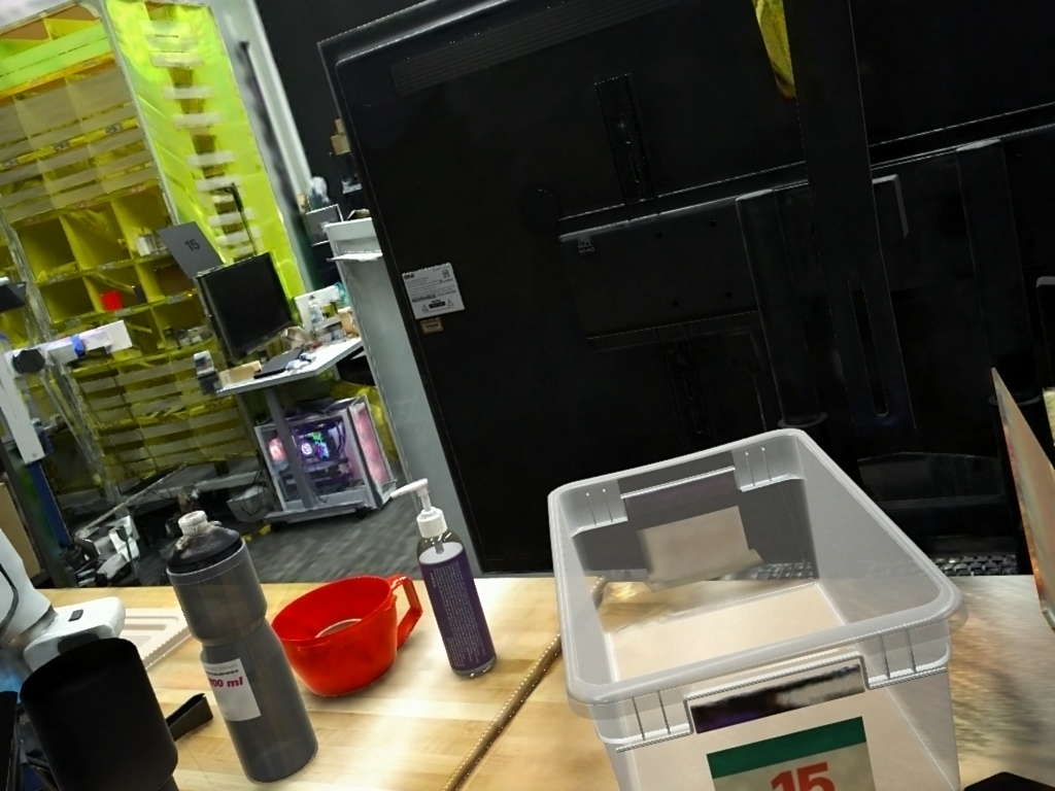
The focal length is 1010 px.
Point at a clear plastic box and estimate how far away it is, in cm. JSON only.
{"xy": [787, 628], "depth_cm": 97.7}
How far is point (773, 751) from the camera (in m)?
0.688
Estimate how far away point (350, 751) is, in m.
0.971
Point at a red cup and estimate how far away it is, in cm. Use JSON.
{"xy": [297, 631], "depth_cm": 114.3}
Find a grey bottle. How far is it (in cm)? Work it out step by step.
Position in the image: (243, 684)
Edges: (208, 681), (285, 651)
Size in pixels = √((285 - 208)² + (681 - 651)²) = 83 px
Real size ≈ 7.2 cm
Distance from the camera = focal length · real size / size in pixels = 1010 · 7.2 / 83 = 87.6 cm
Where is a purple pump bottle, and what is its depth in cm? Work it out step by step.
Position in the image: (440, 578)
Edges: (413, 482), (480, 673)
Size in pixels = √((480 - 413)² + (673 - 482)²) = 202 px
Real size ≈ 21.2 cm
Distance from the camera = focal length · real size / size in pixels = 1010 · 21.2 / 202 = 106.0 cm
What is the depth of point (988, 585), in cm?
95.7
